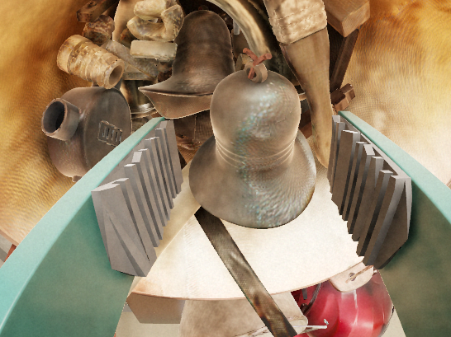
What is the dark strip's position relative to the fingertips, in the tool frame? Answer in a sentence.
From the current fingertip position, the dark strip is reached by moving 0.002 m right, 0.111 m down and 0.020 m forward.

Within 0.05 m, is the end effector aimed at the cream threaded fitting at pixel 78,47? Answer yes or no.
no

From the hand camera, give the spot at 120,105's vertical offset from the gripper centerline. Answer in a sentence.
The TCP, moving up or down in the tool frame to center on the spot at 120,105, needs to go 0.003 m up.

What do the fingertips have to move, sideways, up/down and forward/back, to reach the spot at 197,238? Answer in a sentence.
From the current fingertip position, the spot at 197,238 is reached by moving 0.042 m left, 0.103 m down and 0.064 m forward.

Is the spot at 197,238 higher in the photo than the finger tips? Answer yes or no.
No.

